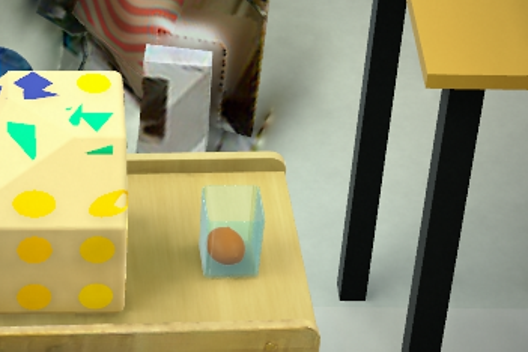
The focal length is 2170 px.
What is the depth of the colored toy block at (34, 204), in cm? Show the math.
Real size ≈ 24.5 cm
Endpoints: (34, 71), (34, 314)
Size in pixels = 314 - 71 = 243 px
Depth = focal length * real size / size in pixels = 2170 * 24.5 / 243 = 218.8 cm
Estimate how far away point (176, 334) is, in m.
2.146
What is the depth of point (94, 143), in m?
2.119
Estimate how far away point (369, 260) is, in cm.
366.2
